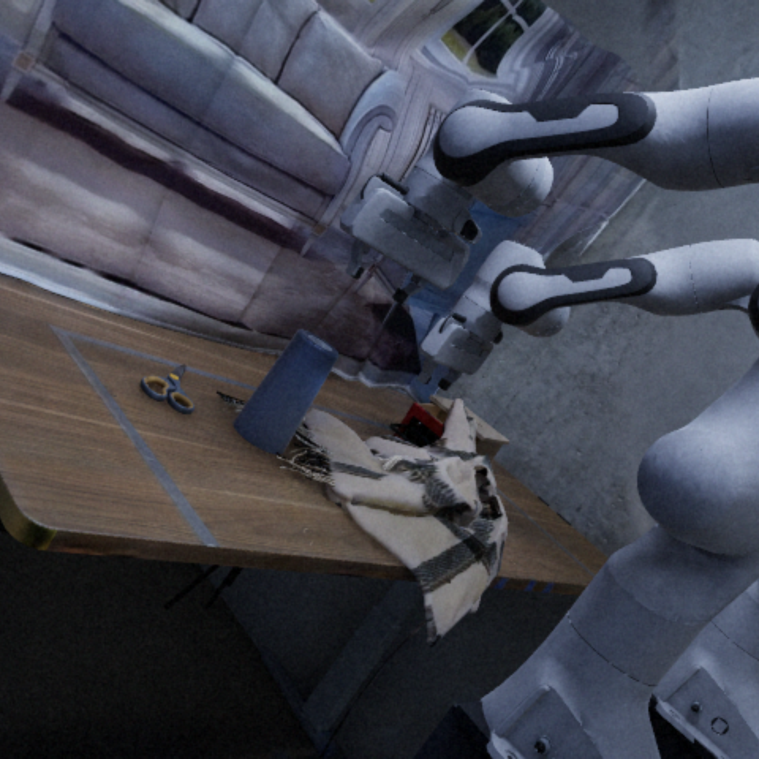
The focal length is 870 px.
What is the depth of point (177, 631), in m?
2.340
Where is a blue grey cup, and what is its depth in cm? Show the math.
Position in the image: (275, 430)
Edges: (252, 444), (325, 341)
Span in the image = √((325 − 252)² + (444 − 341)²) = 126 px
Actual span ≈ 18.3 cm
Distance from the camera = focal length × actual span ÷ span in the image = 870 × 18.3 ÷ 126 = 126.4 cm
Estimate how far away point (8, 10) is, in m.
1.128
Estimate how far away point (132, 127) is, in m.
1.349
